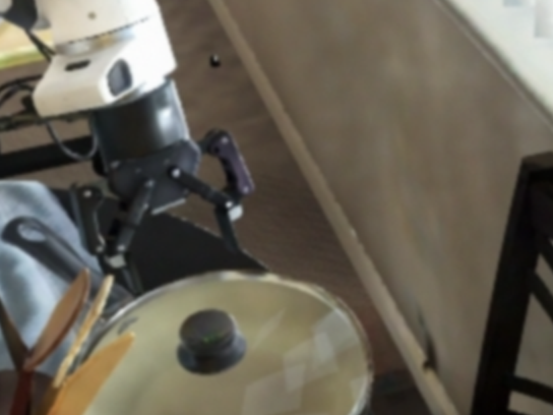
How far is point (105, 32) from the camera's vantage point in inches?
33.89

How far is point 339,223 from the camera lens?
93.95 inches

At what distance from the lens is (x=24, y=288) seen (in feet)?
4.019

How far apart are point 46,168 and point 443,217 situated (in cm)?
123.6

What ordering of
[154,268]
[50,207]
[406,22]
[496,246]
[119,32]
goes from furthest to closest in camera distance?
1. [406,22]
2. [496,246]
3. [50,207]
4. [154,268]
5. [119,32]

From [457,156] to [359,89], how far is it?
0.458m

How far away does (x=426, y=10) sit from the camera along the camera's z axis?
1548mm

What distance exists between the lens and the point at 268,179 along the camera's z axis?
2.636 metres

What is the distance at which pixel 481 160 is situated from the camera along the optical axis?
148.6 centimetres

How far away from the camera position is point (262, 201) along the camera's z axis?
8.440 ft

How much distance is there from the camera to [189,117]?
9.486ft

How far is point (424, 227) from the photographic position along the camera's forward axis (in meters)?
1.823

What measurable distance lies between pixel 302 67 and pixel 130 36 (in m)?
1.564

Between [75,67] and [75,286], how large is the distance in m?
0.165

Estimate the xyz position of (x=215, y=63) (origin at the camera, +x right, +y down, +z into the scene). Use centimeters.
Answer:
(-6.0, -14.0, 110.8)

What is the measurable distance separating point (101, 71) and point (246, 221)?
5.553 ft

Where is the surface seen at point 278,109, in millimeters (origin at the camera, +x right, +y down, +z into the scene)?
(4, -237, 2745)

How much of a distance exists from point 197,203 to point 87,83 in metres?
1.767

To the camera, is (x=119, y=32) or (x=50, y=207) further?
(x=50, y=207)

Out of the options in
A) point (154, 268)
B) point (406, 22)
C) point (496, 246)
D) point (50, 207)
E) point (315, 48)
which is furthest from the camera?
point (315, 48)

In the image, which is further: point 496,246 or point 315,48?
point 315,48

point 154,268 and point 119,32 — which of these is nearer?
point 119,32

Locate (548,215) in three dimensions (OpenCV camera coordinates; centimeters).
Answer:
(25.6, 0.8, 108.2)
